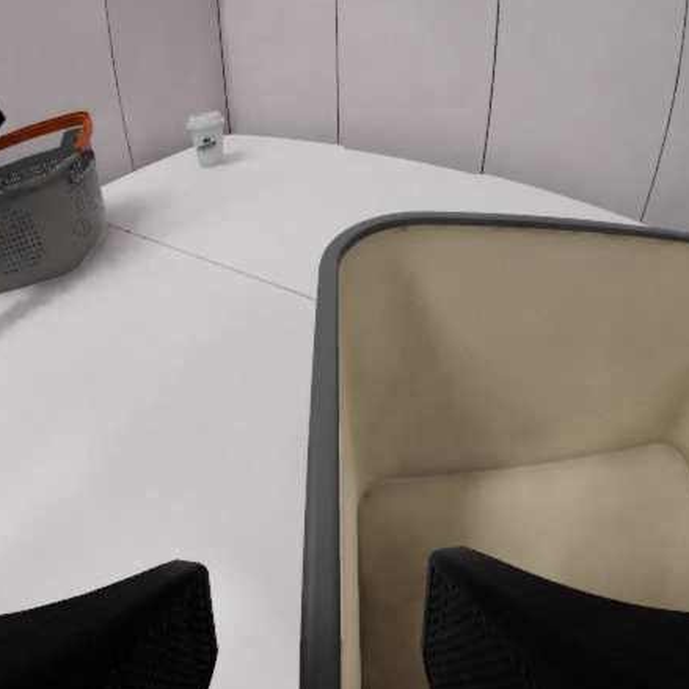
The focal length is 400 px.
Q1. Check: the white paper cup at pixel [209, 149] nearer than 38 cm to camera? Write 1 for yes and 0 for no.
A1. 0

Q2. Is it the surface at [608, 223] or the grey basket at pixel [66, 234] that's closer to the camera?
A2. the surface at [608, 223]

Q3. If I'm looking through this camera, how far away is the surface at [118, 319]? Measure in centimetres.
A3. 45 cm

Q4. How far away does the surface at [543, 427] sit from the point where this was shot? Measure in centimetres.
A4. 27 cm

